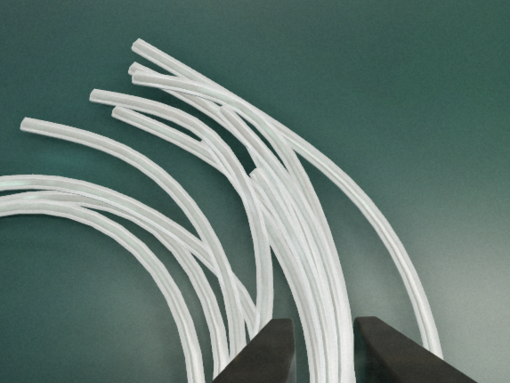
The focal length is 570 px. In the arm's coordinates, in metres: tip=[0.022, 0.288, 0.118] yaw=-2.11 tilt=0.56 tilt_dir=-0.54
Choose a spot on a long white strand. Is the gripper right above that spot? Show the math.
Long white strand: pixel (240, 174)
Where the gripper would land: (309, 352)
Offset right in the picture: about -0.020 m
Offset up in the picture: about 0.055 m
Picture right, in the arm's axes = (cos(yaw), sin(yaw)) = (cos(-2.11), sin(-2.11)) = (-0.513, -0.858)
Picture up, in the arm's axes = (-sin(yaw), cos(yaw)) = (0.858, -0.513)
Move = offset right * picture right + offset up * picture up = -0.020 * (-0.513, -0.858) + 0.055 * (0.858, -0.513) = (0.057, -0.011) m
Target = tip + move = (0.022, 0.288) + (0.057, -0.011) = (0.079, 0.277) m
Length of the move = sqrt(0.057^2 + (-0.011)^2) = 0.058 m
Lined up (within 0.02 m)? 0.058 >= 0.02, so no
